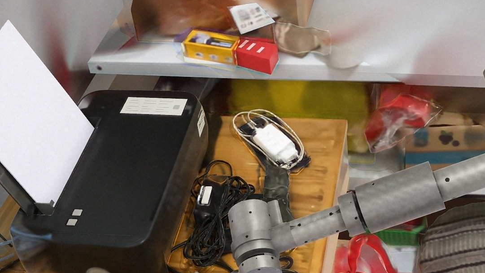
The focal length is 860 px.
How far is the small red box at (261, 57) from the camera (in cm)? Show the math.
Physical size ≈ 8.0 cm
Endpoints: (236, 53), (278, 60)
Apparent size = √((278 − 236)² + (60 − 53)²) = 43 px
Distance from the camera = focal length × physical size / apparent size = 860 × 8.0 / 43 = 160.0 cm
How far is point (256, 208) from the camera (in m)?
1.06
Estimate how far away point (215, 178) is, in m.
1.47
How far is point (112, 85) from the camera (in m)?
1.99
